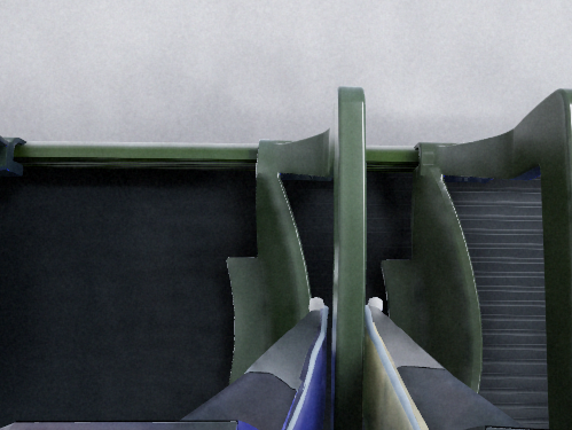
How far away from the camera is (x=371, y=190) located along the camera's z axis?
17.9cm

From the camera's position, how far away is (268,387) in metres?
0.09

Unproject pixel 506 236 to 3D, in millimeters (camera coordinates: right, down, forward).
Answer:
(67, 7, 174)

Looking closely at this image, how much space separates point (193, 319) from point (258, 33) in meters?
0.11

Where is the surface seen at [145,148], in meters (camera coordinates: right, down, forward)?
(-0.040, -0.019, 0.174)

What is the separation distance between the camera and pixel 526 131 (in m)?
0.13

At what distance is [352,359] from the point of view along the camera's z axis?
105 mm

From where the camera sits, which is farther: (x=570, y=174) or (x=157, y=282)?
(x=157, y=282)

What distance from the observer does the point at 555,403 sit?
0.11m

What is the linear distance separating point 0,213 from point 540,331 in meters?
0.17

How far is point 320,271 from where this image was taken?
17.7cm

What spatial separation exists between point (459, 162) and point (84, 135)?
13.9 centimetres

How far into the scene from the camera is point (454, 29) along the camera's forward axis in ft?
0.73

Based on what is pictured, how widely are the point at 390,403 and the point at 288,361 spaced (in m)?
0.02

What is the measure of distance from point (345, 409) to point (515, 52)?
169mm

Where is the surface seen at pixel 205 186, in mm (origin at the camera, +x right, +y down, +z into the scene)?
(-24, -9, 183)

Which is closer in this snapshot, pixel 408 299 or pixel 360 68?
pixel 408 299

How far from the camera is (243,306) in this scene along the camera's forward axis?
17.2 cm

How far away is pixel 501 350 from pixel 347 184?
3.63 inches

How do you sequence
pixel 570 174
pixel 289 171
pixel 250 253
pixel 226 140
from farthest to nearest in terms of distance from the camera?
pixel 226 140 → pixel 250 253 → pixel 289 171 → pixel 570 174

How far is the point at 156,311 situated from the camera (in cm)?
17.9

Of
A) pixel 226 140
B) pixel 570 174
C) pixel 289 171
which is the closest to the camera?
pixel 570 174

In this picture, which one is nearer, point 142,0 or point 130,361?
point 130,361
